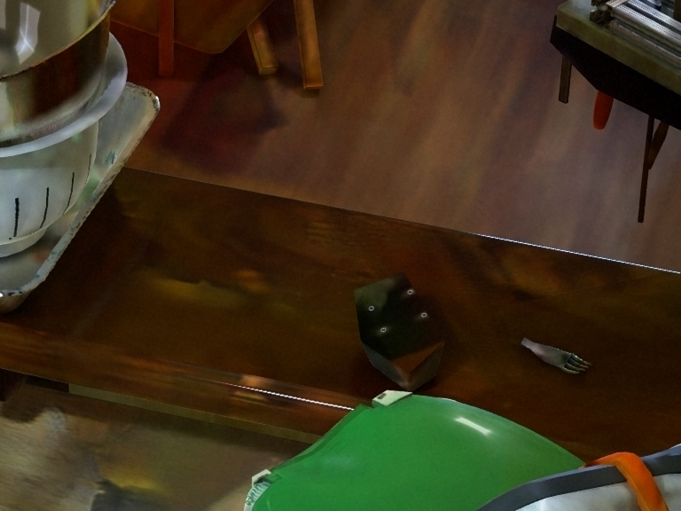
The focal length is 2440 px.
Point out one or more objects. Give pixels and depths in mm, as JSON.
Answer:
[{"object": "fork", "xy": [555, 355], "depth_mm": 2061}, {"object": "dark angular block", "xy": [410, 344], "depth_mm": 1993}]

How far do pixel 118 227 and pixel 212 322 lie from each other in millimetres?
160

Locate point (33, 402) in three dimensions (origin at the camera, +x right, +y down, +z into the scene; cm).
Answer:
(-28.1, 13.4, 222.6)

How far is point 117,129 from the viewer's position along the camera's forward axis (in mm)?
2248

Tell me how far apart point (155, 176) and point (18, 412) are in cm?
25.2

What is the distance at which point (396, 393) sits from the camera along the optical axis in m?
1.887

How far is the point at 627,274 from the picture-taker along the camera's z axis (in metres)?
2.163

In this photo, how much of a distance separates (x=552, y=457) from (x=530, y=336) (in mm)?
242

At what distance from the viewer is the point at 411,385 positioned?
6.563 ft

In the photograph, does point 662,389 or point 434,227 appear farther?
point 434,227

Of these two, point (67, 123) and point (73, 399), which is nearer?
point (67, 123)

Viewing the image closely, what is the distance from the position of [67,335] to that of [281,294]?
0.192m

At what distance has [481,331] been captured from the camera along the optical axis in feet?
6.851

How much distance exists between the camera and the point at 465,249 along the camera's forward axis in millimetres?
2182

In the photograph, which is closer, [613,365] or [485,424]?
[485,424]

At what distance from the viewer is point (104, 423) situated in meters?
2.207

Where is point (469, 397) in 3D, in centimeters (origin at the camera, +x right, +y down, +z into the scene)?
(10.7, 11.8, 201.6)

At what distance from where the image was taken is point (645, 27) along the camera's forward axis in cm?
307.2
